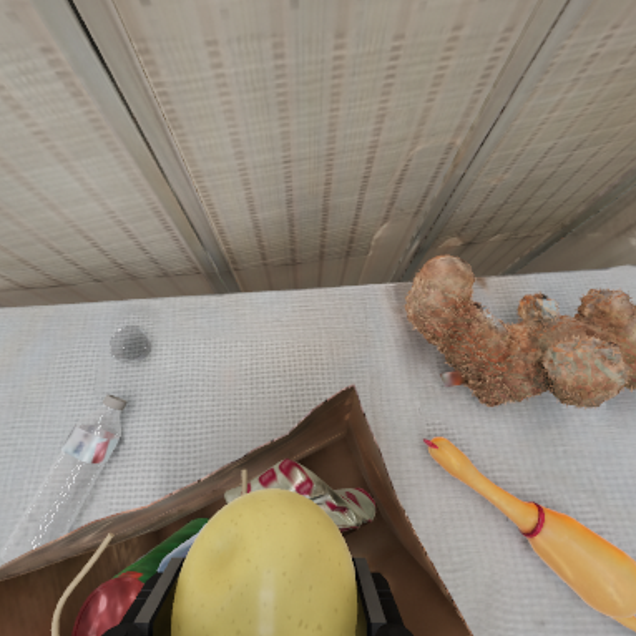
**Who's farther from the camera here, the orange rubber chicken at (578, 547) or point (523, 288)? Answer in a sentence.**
Point (523, 288) is more distant.

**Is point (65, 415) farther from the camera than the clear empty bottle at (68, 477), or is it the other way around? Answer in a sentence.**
My answer is point (65, 415).

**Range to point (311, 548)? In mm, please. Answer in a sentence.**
The camera is 125 millimetres from point (311, 548).

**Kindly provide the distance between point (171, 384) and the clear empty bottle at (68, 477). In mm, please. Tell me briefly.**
Close to 161 millimetres.

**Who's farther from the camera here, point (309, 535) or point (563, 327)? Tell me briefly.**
Looks like point (563, 327).

